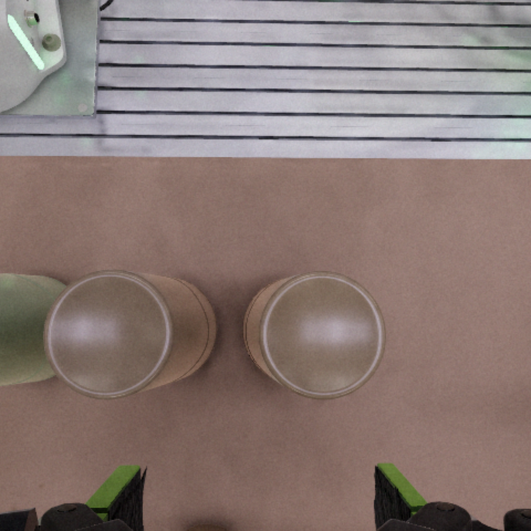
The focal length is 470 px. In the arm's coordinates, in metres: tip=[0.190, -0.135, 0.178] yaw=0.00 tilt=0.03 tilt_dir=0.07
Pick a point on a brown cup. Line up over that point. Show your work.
Brown cup: at (333, 357)
Going straight down, the gripper lands at: (253, 393)
Offset right in the picture: about 0.040 m
Offset up in the picture: about 0.042 m
Picture right, in the arm's axes = (cos(yaw), sin(yaw)) = (cos(0.00), sin(0.00)) = (1.000, 0.000)
Picture up, in the arm's axes = (-sin(yaw), cos(yaw)) = (0.000, 1.000)
Move = offset right * picture right + offset up * picture up = 0.040 * (1.000, 0.000) + 0.042 * (0.000, 1.000) = (0.040, 0.042) m
New position = tip + move = (0.190, -0.135) + (0.040, 0.042) = (0.230, -0.093) m
Length of the move = sqrt(0.040^2 + 0.042^2) = 0.058 m
Lined up to begin with (within 0.02 m)? 0.058 >= 0.02, so no
